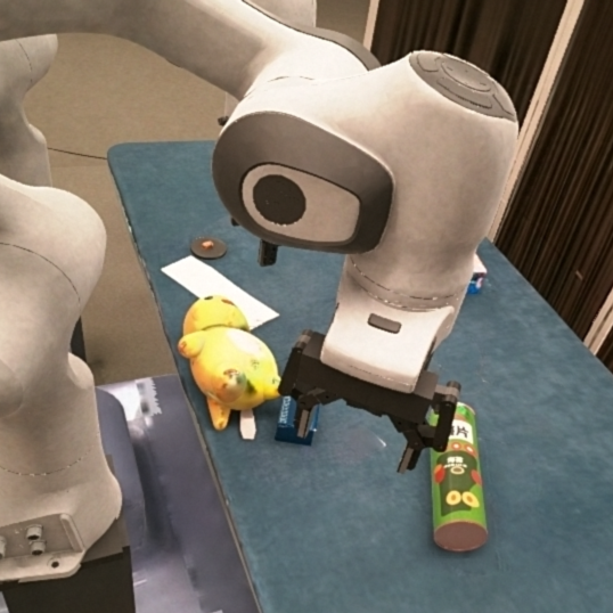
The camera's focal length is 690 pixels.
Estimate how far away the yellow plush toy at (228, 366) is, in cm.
95.7
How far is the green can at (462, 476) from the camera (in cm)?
91.5
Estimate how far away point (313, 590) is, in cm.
81.8
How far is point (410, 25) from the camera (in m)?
1.620
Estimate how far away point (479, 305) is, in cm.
129.5
